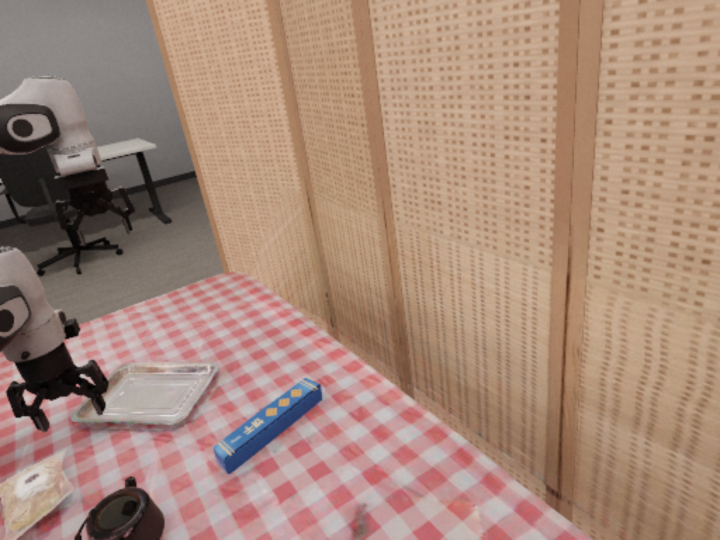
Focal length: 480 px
### Between the metal tray near (142, 395) and the spot at (643, 217), which is nearer the lens?
The spot at (643, 217)

### Who is nearer to the camera, the long blue cookie package near (234, 445) or the spot at (224, 381)?
The long blue cookie package near (234, 445)

### how far away is the spot at (284, 296) from the camera in this shot
I need it in mm.
Around 1976 mm

### What is the depth value of the spot at (567, 395)? I need it in mm.
Around 952 mm

